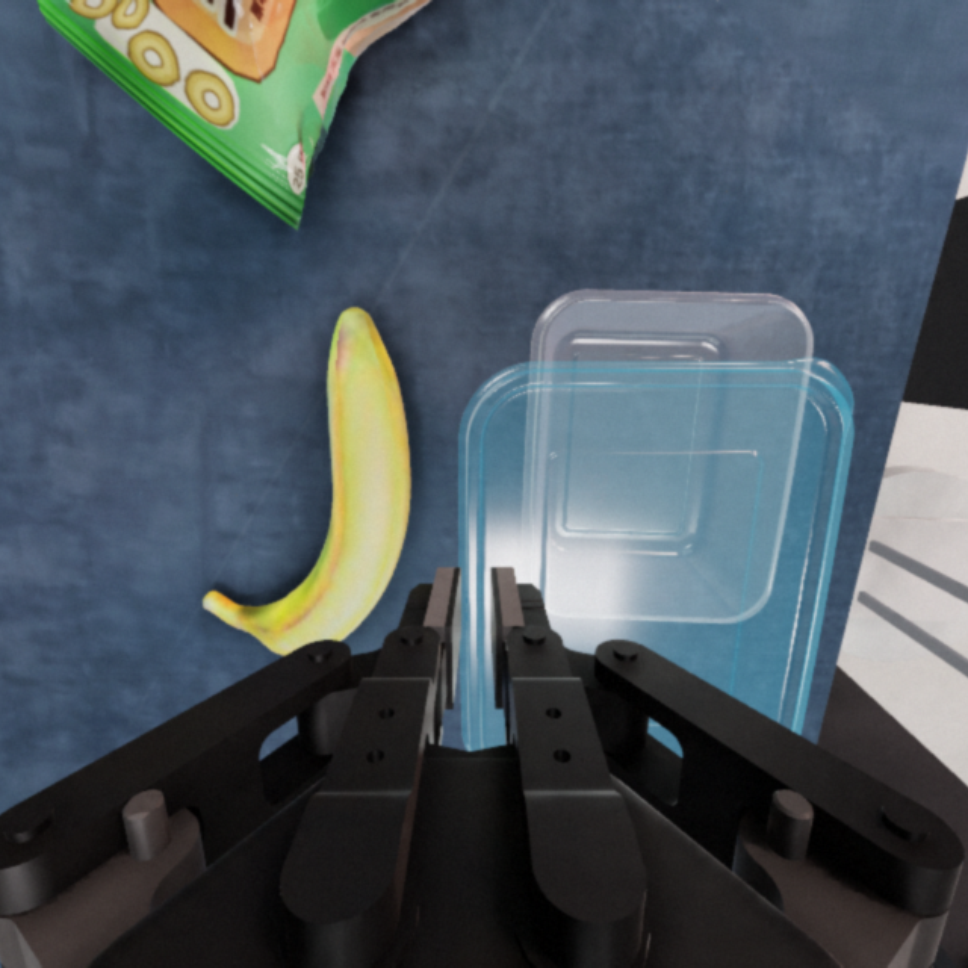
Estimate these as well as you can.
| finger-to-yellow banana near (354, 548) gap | 5 inches |
